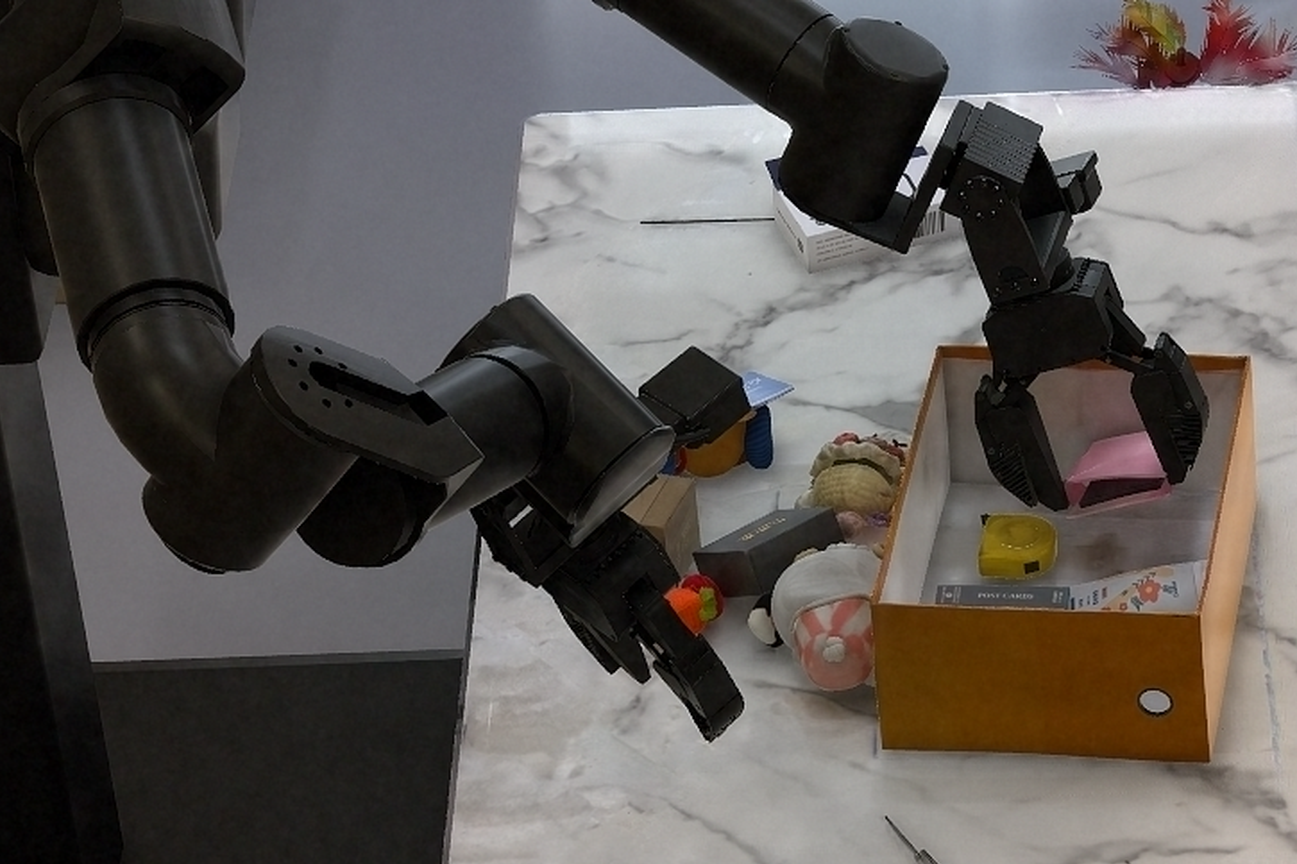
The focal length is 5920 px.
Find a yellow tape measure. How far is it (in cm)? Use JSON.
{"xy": [1027, 539], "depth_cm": 392.1}
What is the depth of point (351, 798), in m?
3.997
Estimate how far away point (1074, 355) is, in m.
3.809
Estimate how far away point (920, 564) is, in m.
3.900
